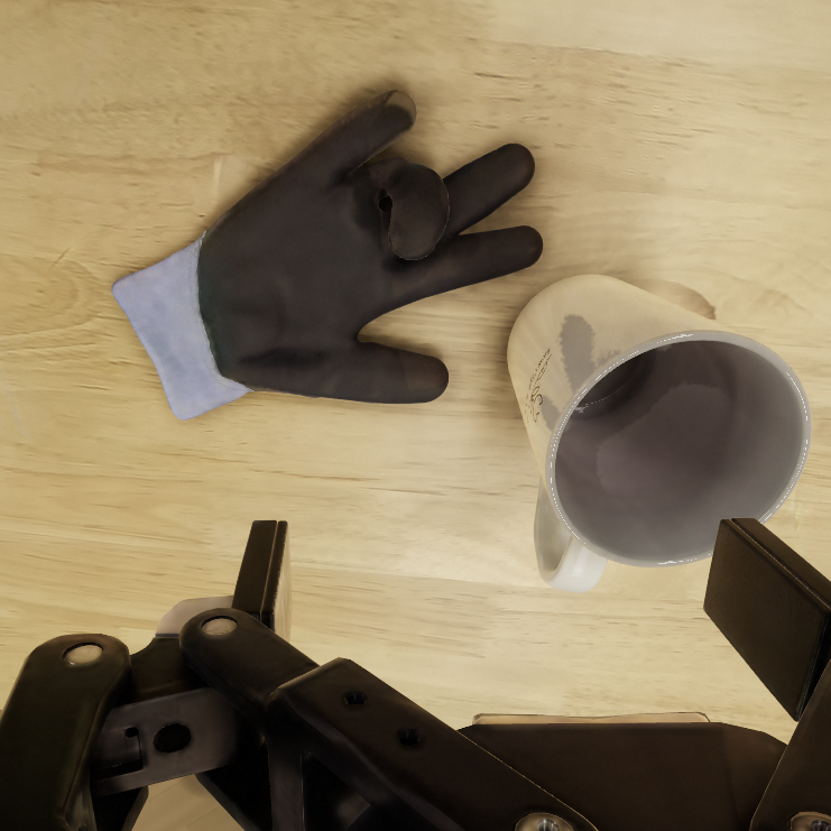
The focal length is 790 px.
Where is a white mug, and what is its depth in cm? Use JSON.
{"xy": [635, 428], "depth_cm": 34.9}
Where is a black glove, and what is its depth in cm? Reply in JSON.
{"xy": [319, 242], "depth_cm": 33.8}
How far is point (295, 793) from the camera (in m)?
0.097
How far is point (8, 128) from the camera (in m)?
0.334
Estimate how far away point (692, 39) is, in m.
0.313
